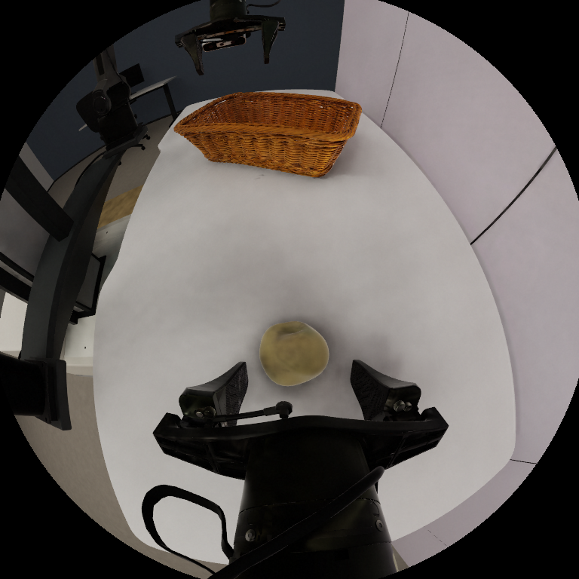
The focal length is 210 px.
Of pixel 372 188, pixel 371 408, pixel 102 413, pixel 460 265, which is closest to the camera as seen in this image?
pixel 371 408

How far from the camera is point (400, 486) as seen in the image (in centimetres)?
13.0

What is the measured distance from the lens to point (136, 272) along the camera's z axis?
22.9 centimetres

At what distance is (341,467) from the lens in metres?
0.054

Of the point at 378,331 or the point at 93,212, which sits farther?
the point at 93,212

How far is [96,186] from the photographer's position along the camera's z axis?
282 millimetres

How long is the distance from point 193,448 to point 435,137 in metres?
0.537

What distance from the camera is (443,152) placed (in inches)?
10.08

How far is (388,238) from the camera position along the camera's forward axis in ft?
0.819

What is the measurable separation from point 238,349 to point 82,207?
44.6 cm

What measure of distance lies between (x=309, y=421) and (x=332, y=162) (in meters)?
0.302

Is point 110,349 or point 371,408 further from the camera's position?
point 110,349

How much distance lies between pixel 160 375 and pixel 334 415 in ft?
0.599

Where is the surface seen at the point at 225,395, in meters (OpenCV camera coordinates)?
(-0.039, 0.064, 0.112)

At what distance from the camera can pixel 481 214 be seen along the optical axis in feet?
0.727

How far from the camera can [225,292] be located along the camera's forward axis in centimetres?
21.9

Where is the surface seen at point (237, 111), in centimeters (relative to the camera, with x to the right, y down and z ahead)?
(-11.0, -37.9, 32.2)
